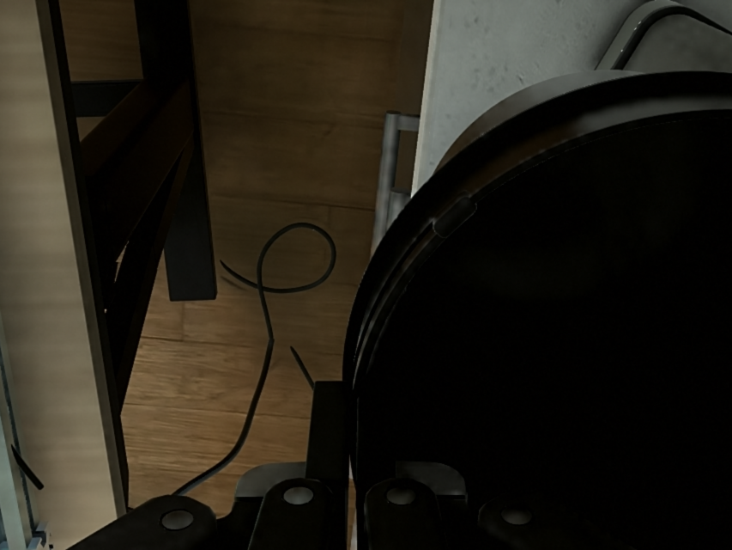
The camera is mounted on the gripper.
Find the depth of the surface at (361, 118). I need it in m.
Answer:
~1.52 m
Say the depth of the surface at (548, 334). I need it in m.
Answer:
~0.29 m
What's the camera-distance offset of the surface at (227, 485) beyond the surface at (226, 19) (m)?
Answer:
~0.33 m
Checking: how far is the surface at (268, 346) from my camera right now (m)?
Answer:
~1.67 m
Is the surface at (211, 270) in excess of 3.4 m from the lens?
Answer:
no
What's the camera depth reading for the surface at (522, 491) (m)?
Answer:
~0.15 m
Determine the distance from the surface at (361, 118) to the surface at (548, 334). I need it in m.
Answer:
~1.26 m
